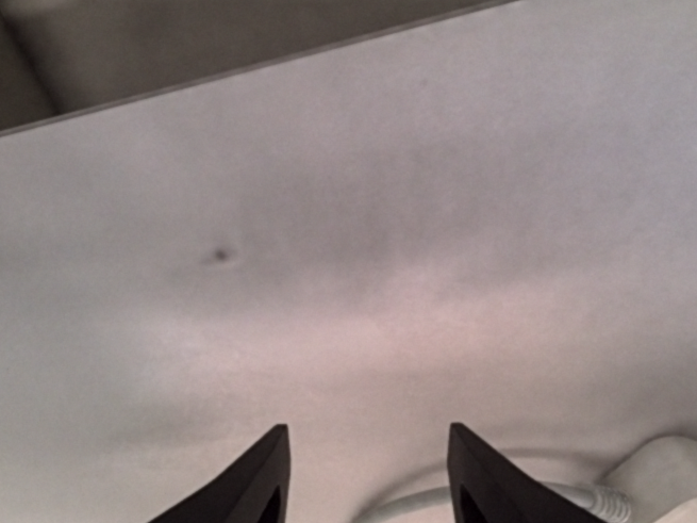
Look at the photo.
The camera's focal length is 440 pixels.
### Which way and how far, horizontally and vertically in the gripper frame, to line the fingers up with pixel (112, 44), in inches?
Aligning the claw with pixel (112, 44) in gripper coordinates takes 4.0 inches to the left and 4.0 inches up.

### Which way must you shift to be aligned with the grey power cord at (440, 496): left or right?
It's right for the grey power cord at (440, 496).

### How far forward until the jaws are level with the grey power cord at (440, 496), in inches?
Looks like 1.8 inches.

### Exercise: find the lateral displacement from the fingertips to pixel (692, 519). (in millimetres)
122 millimetres to the right, approximately.

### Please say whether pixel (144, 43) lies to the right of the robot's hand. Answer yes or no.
no

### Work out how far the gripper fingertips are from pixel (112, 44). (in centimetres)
18.5 centimetres, roughly.

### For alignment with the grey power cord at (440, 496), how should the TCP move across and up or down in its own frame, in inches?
Shift 1.2 inches to the right and 2.7 inches down.

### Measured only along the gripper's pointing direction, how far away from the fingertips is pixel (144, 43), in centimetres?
Approx. 11.5 centimetres.

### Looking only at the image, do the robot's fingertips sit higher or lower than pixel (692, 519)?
In the image, the robot's fingertips appear higher than pixel (692, 519).

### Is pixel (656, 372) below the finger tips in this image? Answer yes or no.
No.

